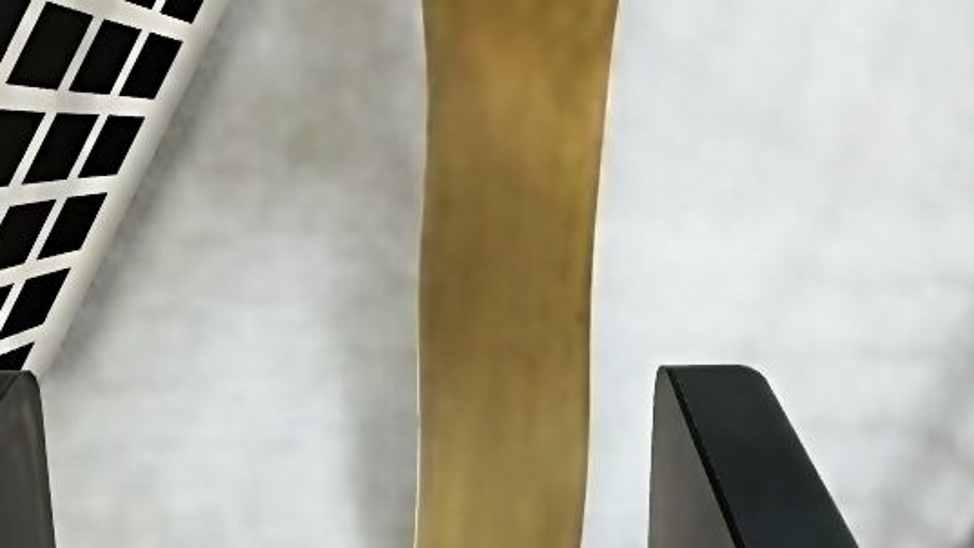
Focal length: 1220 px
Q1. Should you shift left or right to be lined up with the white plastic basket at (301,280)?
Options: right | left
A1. left

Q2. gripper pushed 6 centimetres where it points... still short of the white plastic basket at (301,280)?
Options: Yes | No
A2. Yes

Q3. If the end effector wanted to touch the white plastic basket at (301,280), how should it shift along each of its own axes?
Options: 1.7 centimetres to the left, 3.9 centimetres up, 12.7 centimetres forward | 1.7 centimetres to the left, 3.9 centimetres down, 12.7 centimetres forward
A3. 1.7 centimetres to the left, 3.9 centimetres down, 12.7 centimetres forward

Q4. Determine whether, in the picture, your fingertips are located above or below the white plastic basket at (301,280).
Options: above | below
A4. below

